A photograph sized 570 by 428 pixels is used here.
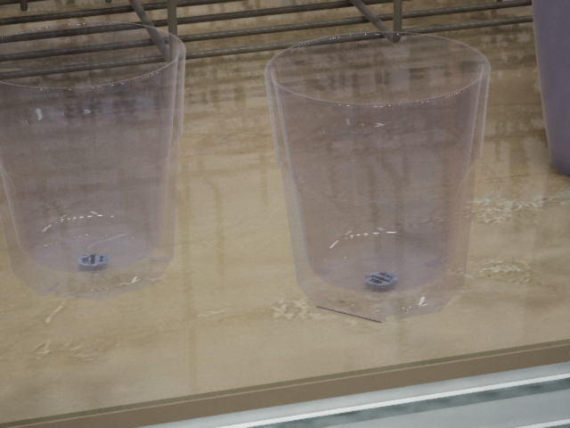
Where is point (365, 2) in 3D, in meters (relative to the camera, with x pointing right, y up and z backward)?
(0.042, 0.109, -0.954)

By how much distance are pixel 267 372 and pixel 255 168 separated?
19.5 centimetres

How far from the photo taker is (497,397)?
646 millimetres

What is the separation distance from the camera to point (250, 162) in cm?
83.8

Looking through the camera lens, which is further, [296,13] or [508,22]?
[296,13]

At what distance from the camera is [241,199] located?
799mm

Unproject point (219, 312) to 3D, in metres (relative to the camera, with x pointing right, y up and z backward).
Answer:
(-0.025, -0.037, -0.697)

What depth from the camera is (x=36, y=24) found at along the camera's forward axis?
104.4cm

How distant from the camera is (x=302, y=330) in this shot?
0.68 metres

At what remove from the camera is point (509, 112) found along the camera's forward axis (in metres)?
0.89

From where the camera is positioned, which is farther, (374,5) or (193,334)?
(374,5)

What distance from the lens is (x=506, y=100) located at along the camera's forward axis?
904mm

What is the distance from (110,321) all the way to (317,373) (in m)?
0.09

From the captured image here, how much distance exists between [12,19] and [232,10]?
0.16m

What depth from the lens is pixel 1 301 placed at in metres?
0.71

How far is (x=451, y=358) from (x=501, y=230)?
11.4 centimetres

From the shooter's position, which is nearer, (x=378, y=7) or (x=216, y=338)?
(x=216, y=338)
